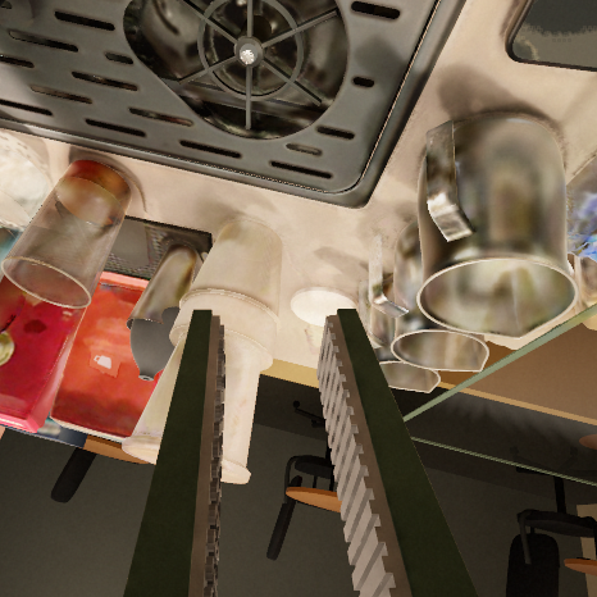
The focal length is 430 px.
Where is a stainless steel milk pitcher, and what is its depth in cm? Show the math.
Position in the image: (505, 292)
Opposite edges: (497, 336), (499, 115)
Span in pixels = sqrt((499 - 497)^2 + (336 - 115)^2) = 221 px
True span ≈ 12.2 cm
Distance from the camera = focal length * true span / span in pixels = 430 * 12.2 / 221 = 23.7 cm
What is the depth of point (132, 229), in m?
0.408
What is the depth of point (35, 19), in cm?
25.1
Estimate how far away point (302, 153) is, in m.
0.290
